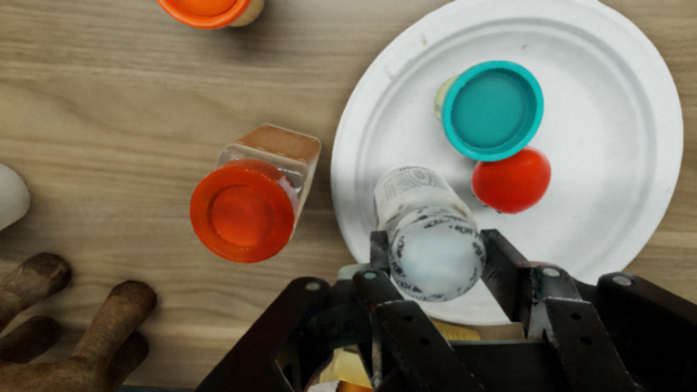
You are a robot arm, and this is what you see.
What distance is pixel x=535, y=163 from the camera at (centimeters)? Leave out the unit.
20.8

Need depth of pixel x=418, y=41 from the camera. Give it in centimeters. Leave out the unit.
21.3

From this vantage point, how far off is the red toy located at x=492, y=183 (centimeters)? Leave out the unit.
22.0

